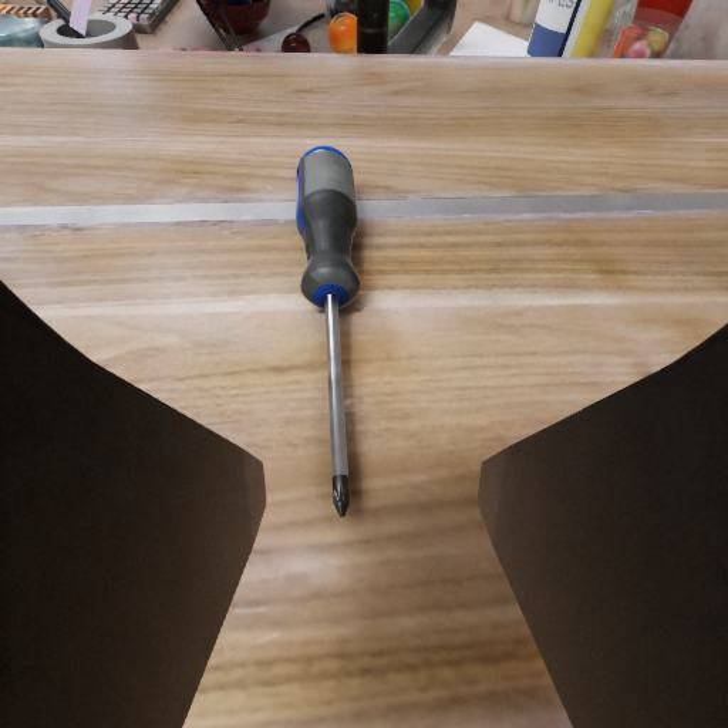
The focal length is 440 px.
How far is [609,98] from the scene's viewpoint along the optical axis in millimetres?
394

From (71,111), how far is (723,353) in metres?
0.443

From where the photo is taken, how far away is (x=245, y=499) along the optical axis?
8.7 centimetres

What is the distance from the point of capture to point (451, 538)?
0.525 feet

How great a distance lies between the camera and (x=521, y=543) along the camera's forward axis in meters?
0.078

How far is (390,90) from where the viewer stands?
0.388 m

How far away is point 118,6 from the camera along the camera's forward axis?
2.549 ft

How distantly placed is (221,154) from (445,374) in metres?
0.233

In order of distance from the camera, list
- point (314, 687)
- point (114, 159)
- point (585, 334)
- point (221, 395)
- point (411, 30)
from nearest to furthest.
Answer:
point (314, 687) → point (221, 395) → point (585, 334) → point (114, 159) → point (411, 30)

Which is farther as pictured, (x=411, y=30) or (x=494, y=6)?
(x=494, y=6)

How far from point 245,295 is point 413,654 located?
0.174 m

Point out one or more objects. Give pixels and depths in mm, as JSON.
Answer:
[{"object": "screwdriver", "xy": [336, 209], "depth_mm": 228}]

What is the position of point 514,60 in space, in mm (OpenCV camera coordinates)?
(149, -301, 441)

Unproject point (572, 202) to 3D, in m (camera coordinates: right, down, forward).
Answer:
(0.137, -0.106, 0.293)

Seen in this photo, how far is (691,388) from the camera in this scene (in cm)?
3.9

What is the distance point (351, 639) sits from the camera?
140 millimetres

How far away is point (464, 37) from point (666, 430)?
3.251 feet

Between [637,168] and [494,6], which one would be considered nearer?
[637,168]
